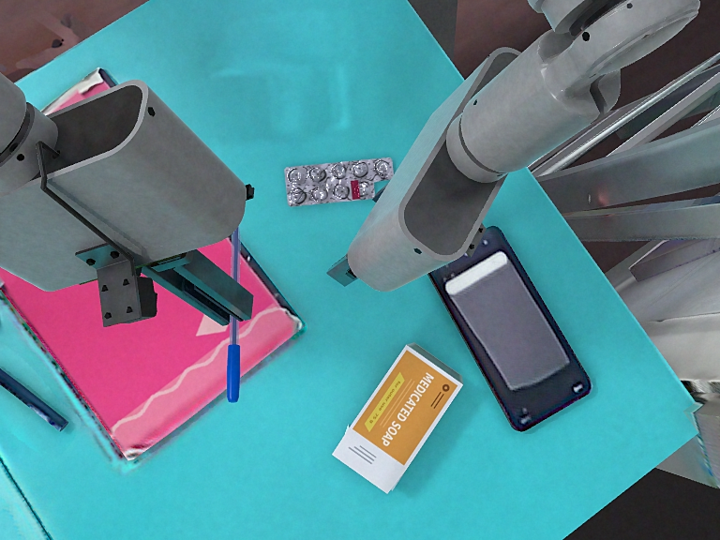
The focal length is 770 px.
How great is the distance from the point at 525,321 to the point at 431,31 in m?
1.010

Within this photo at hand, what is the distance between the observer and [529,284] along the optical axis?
67.9 cm

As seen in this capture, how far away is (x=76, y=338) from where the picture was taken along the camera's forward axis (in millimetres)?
659

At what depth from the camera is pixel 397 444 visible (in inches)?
24.97

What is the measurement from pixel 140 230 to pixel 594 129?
4.511 ft

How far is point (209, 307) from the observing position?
1.722 ft

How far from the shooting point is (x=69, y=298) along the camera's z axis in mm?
662

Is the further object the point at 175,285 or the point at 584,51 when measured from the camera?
the point at 175,285

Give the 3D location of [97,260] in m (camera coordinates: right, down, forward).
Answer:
(-0.150, -0.006, 0.441)

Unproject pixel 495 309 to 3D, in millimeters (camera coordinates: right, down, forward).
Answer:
(119, 35, 675)

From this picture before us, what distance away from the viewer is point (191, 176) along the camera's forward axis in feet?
1.295

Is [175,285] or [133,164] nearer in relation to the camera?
[133,164]

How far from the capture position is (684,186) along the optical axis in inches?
25.17

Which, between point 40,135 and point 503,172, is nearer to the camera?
point 40,135

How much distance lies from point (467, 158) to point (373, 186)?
24.3 cm

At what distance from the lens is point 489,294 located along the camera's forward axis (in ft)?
2.219

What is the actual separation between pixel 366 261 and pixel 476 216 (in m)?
0.078
